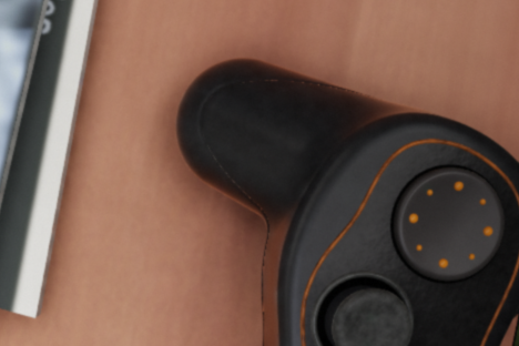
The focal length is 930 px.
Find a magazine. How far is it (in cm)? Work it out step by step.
Location: (57, 60)
Opposite edges: (21, 118), (74, 128)
Span in the image = √((74 − 21)² + (128 − 118)²) = 54 px
Real span ≈ 1.4 cm
Distance from the camera = focal length × real span / span in the image = 930 × 1.4 / 54 = 24.1 cm
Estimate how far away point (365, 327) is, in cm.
19.7
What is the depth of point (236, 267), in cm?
25.0
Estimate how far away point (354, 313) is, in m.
0.195
